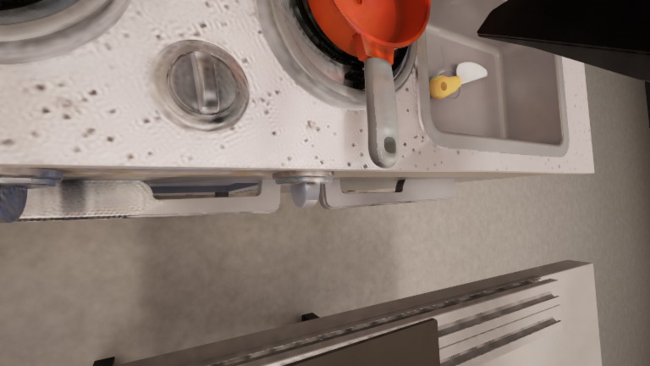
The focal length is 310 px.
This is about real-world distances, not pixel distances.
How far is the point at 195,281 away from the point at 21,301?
303 millimetres

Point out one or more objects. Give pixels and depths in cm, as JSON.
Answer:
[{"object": "panel knob", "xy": [301, 191], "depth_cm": 25.9}, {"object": "orange pot", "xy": [375, 28], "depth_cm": 22.0}, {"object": "stove knob", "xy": [210, 85], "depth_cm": 16.2}, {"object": "knife", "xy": [474, 73], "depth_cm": 40.9}]

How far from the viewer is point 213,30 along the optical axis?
0.610ft

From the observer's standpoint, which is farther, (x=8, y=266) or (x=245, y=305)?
(x=245, y=305)

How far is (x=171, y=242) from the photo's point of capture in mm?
703

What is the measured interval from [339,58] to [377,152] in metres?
0.084

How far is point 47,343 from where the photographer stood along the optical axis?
0.588 metres

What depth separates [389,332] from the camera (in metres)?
0.162

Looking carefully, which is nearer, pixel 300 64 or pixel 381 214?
pixel 300 64

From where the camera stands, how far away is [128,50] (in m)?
0.163

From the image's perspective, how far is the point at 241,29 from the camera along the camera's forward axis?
0.638 feet

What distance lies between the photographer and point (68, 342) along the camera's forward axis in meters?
0.603

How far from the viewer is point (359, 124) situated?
0.768ft

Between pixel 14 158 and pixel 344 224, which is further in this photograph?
pixel 344 224

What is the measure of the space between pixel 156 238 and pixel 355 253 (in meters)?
0.543

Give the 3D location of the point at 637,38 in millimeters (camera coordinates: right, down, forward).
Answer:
(98, -45, 96)

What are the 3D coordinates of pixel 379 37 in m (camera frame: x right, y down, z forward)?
(0.040, -0.105, 0.222)

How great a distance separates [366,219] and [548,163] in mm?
638
